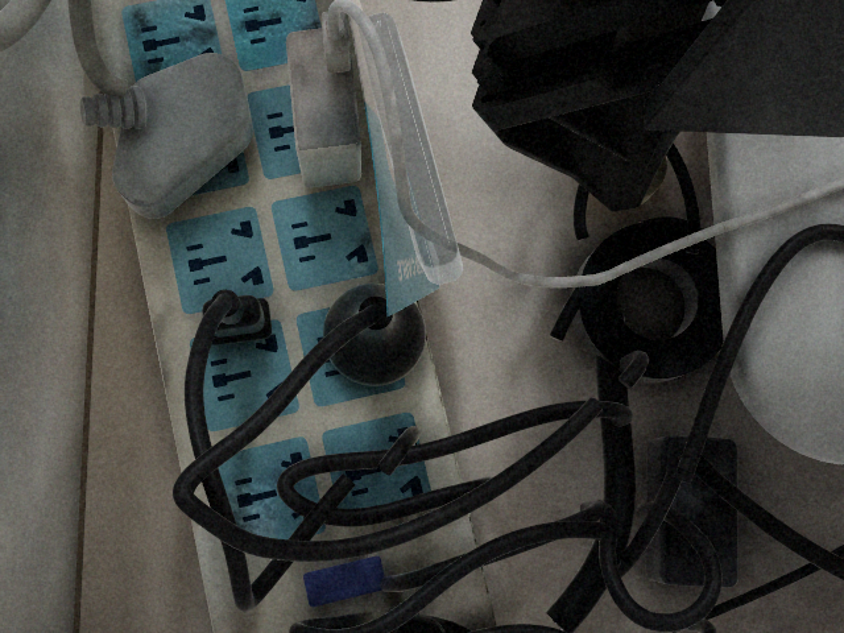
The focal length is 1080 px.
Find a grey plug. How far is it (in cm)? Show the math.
Location: (202, 121)
Edges: (114, 159), (250, 111)
Size in the image = sqrt((250 - 114)**2 + (159 - 111)**2) = 144 px
True size ~ 5.1 cm
Depth = focal length * true size / size in the image = 1080 * 5.1 / 144 = 38.2 cm
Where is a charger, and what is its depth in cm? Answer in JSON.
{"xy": [331, 65], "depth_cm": 36.2}
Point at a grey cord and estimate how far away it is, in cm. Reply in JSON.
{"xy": [85, 37], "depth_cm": 35.8}
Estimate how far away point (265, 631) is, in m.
0.379
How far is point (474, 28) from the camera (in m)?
0.351
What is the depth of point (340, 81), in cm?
37.1
